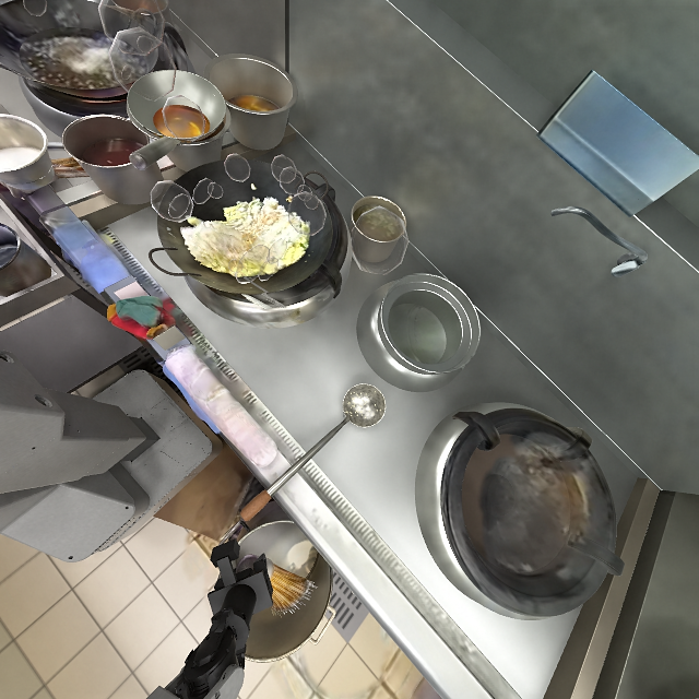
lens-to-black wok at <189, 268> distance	0.675 m.
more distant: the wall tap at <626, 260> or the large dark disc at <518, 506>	The large dark disc.
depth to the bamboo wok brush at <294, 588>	0.680 m.
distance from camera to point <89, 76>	0.863 m.
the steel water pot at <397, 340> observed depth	0.912 m.
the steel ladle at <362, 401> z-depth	0.819 m.
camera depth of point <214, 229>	0.729 m.
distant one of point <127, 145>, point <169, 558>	Point <169, 558>.
